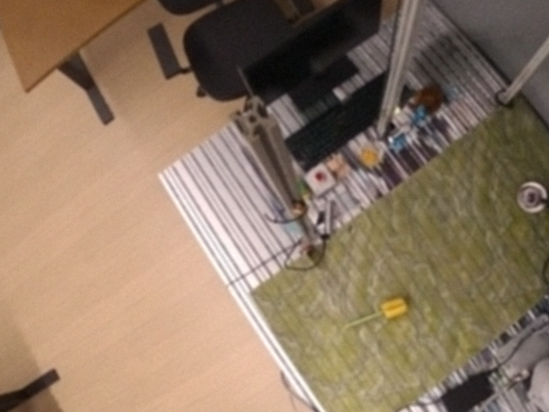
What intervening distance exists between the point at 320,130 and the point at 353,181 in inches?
8.05

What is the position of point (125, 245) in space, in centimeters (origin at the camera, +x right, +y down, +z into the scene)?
(-79.4, 21.2, 235.0)

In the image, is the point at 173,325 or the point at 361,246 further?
the point at 173,325

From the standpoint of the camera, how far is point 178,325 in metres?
2.237

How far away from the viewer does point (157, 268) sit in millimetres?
2303

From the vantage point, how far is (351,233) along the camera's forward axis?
4.748 ft

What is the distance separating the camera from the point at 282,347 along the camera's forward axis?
55.95 inches

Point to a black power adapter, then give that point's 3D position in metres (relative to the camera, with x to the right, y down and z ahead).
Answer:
(454, 399), at (0.571, 0.610, 1.285)

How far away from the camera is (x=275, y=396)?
2109mm

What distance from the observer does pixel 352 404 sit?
4.443ft

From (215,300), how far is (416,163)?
1.244m

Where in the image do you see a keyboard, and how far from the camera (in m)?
[333,120], 1.498 m

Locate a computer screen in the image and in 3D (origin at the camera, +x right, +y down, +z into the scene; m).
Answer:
[311, 44], at (0.108, -0.462, 1.252)

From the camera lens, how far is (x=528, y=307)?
131.8 cm

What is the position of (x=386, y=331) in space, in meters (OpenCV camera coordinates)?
(0.354, 0.394, 1.379)

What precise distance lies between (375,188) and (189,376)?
1398 mm

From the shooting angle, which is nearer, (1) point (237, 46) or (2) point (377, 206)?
(2) point (377, 206)

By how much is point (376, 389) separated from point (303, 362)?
0.826 feet

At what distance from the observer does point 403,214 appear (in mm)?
1432

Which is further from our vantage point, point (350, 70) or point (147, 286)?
point (147, 286)
